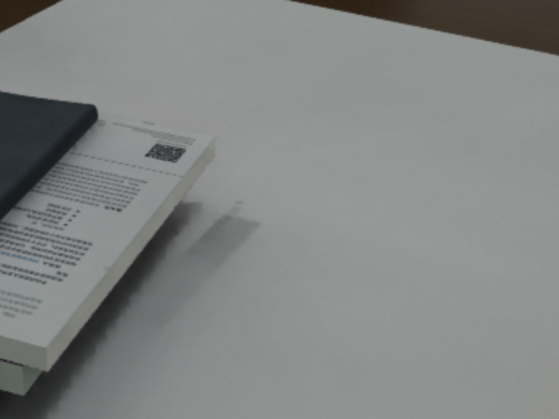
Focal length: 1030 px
**Question:** Give the depth of the white book at (84, 211) relative to the camera. (in inches) Roughly is fine. Return JSON.
**Answer:** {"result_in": 23}

**Question:** How far away does pixel (373, 361) sit from the point where this was shot? (in inches) Roughly is fine. Return JSON.
**Answer:** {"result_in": 23}

**Question:** From where this photo was taken, how far away is pixel (262, 119)? (in inches) Roughly is fine. Return JSON.
**Answer:** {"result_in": 33}

**Question:** Camera-to-pixel (536, 101) range? (in inches) Roughly is fine. Return JSON.
**Answer:** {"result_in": 36}

**Question:** Check whether the distance from the camera to pixel (321, 13) is below 100 inches. Return JSON.
**Answer:** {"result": true}

**Question:** Which one is closer to the lens, pixel (302, 97) or pixel (463, 393), in this image? Return JSON.
**Answer:** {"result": "pixel (463, 393)"}

**Question:** Is pixel (40, 280) less than 26 inches out from the lens? Return JSON.
**Answer:** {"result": true}

